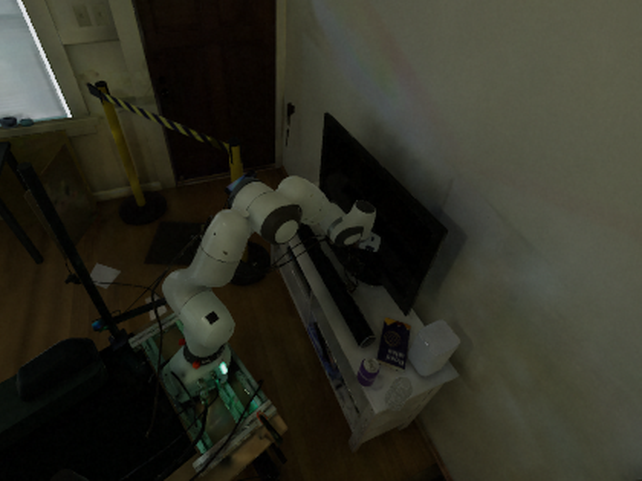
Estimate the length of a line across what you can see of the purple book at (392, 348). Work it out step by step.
True size ~ 18.6 cm
Opposite edges: (389, 367), (398, 322)
Size in the image = sqrt((398 - 389)**2 + (367 - 322)**2) = 46 px
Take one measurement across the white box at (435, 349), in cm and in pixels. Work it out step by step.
True size ~ 13.0 cm
Opposite edges: (417, 335), (447, 359)
Size in the image = sqrt((447 - 417)**2 + (359 - 335)**2) = 38 px
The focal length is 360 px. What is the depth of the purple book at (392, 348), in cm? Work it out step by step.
Distance from the camera = focal length * true size / size in the image = 360 * 18.6 / 46 = 145.6 cm
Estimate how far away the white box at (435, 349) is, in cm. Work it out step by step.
Distance from the camera = focal length * true size / size in the image = 360 * 13.0 / 38 = 123.2 cm
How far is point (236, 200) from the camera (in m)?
0.93
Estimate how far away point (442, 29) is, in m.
1.14
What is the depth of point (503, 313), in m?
1.14
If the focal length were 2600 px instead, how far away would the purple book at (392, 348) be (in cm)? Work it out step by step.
Distance from the camera = focal length * true size / size in the image = 2600 * 18.6 / 46 = 1051.3 cm
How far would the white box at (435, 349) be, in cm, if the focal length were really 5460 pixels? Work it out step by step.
Distance from the camera = focal length * true size / size in the image = 5460 * 13.0 / 38 = 1867.9 cm
